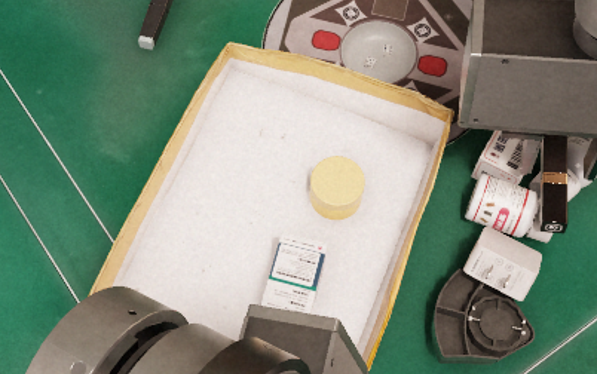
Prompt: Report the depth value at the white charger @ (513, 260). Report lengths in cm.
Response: 62.0 cm

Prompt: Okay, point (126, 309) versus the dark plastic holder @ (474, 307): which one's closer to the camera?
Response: point (126, 309)

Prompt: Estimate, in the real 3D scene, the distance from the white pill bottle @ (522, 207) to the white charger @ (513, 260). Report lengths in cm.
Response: 5.0 cm

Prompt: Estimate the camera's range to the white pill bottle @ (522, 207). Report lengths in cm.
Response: 65.2 cm

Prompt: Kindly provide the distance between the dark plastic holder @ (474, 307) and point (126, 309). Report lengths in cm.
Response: 43.0 cm

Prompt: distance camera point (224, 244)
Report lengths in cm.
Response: 67.1 cm

